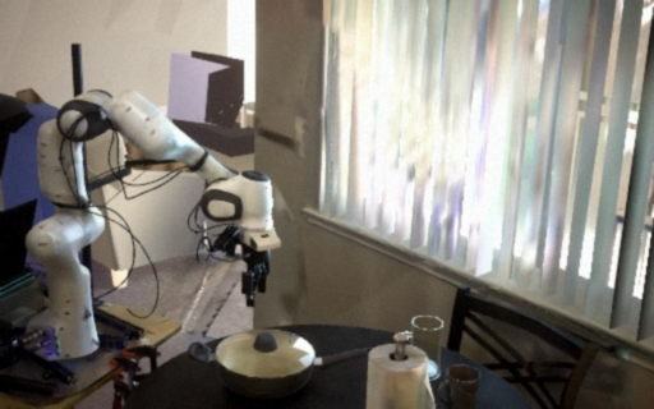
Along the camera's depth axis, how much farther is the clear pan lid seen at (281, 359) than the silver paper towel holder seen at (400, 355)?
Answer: 0.38 m
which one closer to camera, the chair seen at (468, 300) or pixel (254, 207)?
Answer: pixel (254, 207)
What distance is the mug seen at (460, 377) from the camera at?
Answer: 2.24 m
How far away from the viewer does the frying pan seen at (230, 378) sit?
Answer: 2.21 m
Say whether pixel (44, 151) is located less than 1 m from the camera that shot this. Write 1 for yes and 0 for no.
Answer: 0
